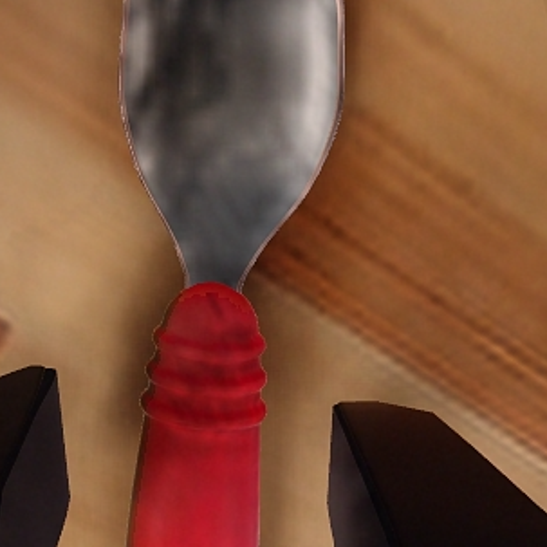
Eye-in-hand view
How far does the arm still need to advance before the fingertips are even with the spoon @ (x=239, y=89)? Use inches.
0.5 in.

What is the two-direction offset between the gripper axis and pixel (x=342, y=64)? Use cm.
2.0 cm right, 5.4 cm up.

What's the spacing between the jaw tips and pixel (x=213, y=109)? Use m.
0.049 m.

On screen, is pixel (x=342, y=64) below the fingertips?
No.

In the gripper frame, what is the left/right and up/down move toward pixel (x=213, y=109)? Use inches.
0.1 in right, 1.9 in up.

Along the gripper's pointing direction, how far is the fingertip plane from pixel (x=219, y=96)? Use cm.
1.2 cm.

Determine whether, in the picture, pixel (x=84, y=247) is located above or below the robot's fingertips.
Above.

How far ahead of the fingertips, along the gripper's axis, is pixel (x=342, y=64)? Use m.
0.008 m.

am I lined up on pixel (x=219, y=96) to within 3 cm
No.

